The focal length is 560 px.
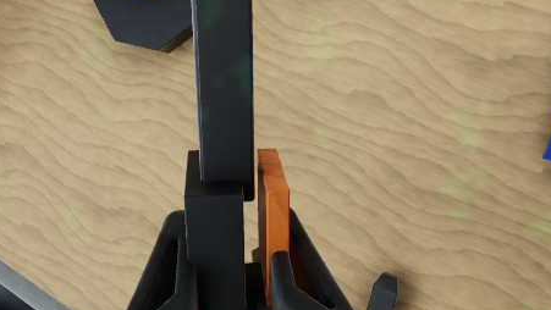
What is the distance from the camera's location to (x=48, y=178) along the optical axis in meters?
0.233

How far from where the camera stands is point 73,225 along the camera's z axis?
0.230 metres

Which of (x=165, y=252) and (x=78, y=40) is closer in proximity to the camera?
(x=165, y=252)

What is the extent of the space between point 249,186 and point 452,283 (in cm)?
12.4

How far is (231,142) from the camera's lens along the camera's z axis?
0.261ft

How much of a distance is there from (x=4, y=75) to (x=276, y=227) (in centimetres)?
20.1

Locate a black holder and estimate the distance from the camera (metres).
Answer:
(231, 139), 0.079 metres

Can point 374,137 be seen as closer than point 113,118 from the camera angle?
Yes

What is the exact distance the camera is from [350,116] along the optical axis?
0.629 ft

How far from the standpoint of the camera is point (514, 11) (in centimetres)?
17.4

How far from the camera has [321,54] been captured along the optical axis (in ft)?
0.635

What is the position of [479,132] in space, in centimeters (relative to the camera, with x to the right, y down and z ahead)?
(6.4, -0.7, 17.9)

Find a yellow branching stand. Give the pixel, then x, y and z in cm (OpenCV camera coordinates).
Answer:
(145,6), at (-4.8, -5.5, 20.3)

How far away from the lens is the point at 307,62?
19.5 centimetres

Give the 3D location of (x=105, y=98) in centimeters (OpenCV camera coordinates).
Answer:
(-6.9, -2.3, 22.2)

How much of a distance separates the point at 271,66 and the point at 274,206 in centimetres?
12.6

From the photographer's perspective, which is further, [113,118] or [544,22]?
[113,118]

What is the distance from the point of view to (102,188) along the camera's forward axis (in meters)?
0.225
